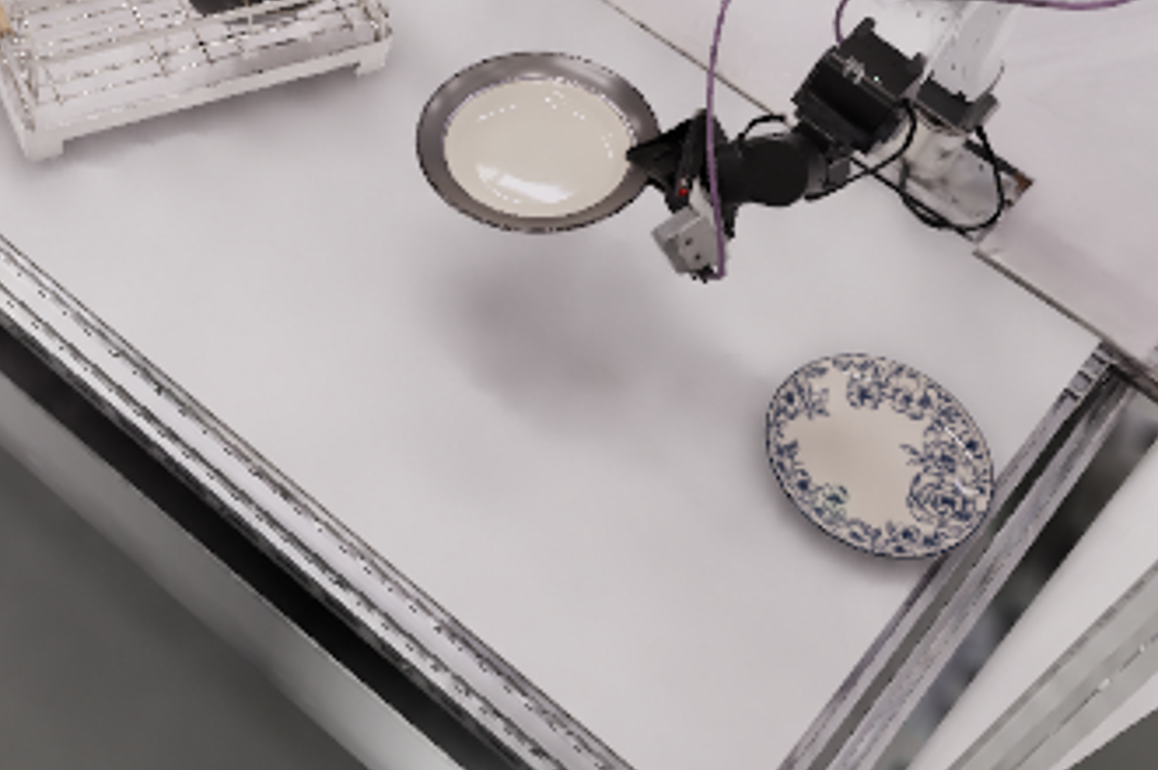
1. Quick one: is the plate at (x=519, y=159) under 0.29 metres wide?
(A) No
(B) Yes
B
2. What's the depth of the wire dish rack at (x=285, y=1) in this frame?
(A) 2.86 metres
(B) 1.87 metres
(C) 4.39 metres
(D) 6.72 metres
B
